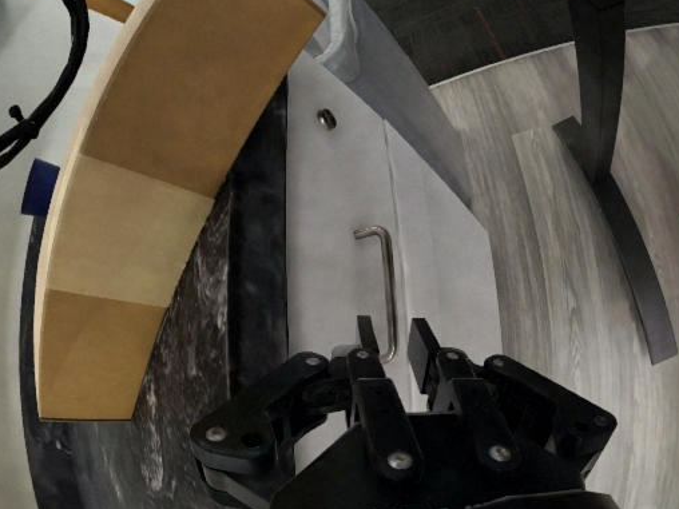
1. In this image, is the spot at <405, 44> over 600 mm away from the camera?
Yes.
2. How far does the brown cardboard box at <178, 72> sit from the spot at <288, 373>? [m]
0.137 m.
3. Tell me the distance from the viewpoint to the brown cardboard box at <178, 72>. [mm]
127 mm.
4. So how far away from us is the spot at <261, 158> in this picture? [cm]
19.0 cm.
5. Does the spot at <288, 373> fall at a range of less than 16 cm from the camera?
Yes.
